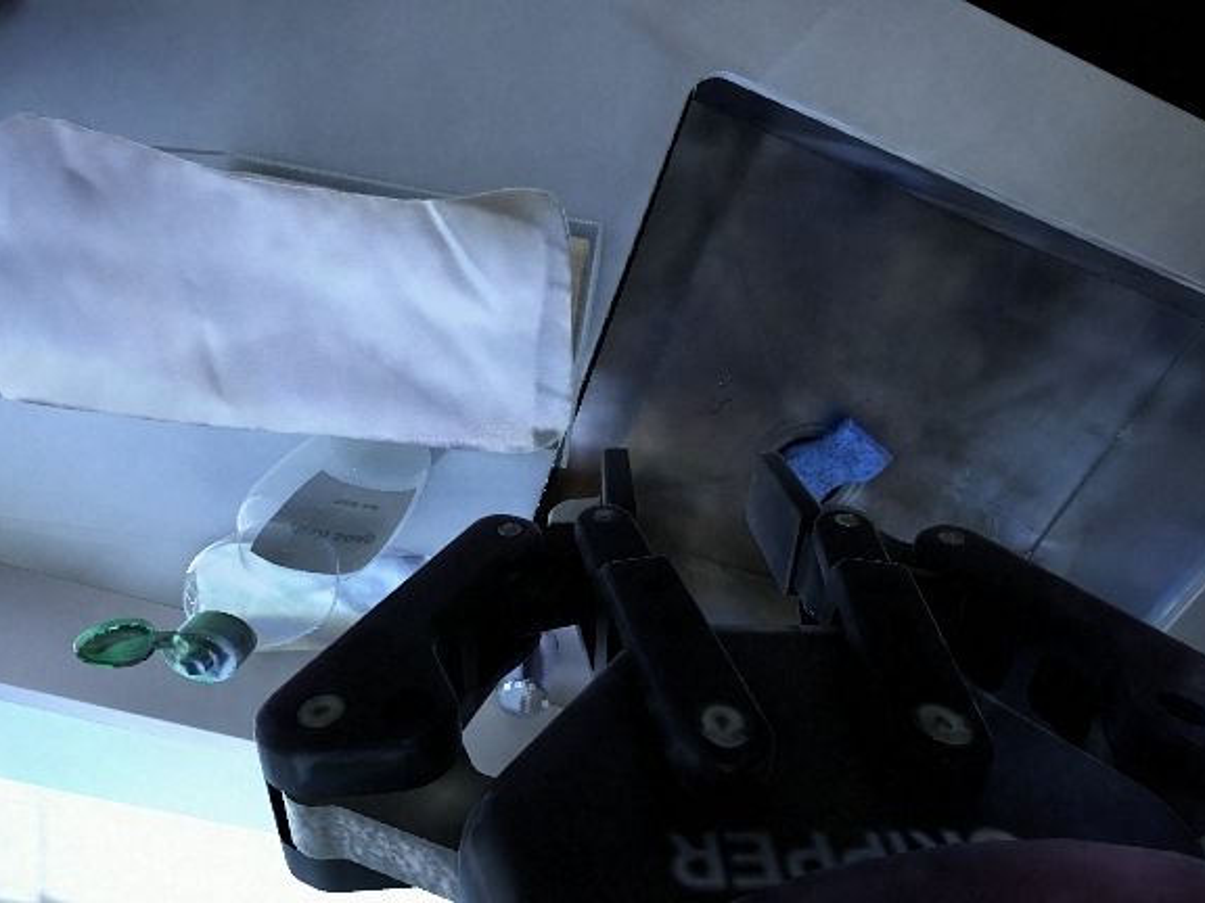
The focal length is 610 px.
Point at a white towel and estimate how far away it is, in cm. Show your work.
Location: (91, 308)
Endpoints: (252, 430), (287, 184)
Span in the image = sqrt((287 - 252)^2 + (430 - 184)^2) = 248 px
Real span ≈ 10.4 cm
Depth = focal length * real span / span in the image = 610 * 10.4 / 248 = 25.6 cm
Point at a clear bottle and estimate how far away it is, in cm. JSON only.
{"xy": [277, 586], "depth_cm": 28.2}
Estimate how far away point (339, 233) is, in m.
0.234
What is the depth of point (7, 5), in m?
0.345
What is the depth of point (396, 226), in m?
0.232
